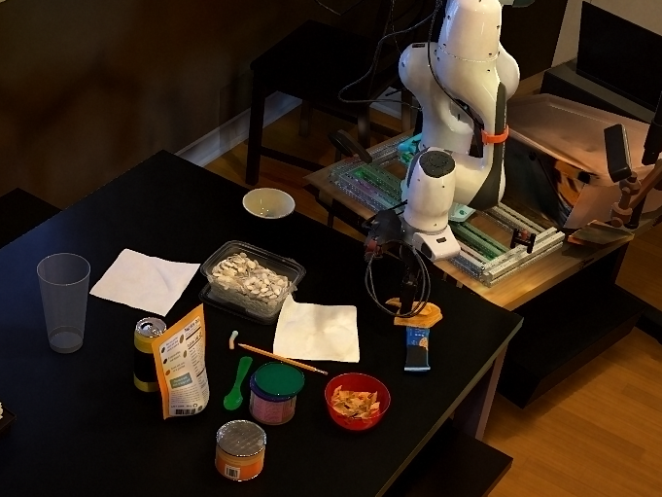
From the lens, the green lid at <283, 379> is about 7 ft away.
From the lens, the surface at <567, 471> is about 10 ft away.
From the lens, the tall clear cup at <70, 307> is about 7 ft away.
From the lens, the white napkin at <311, 341> is about 7 ft away.
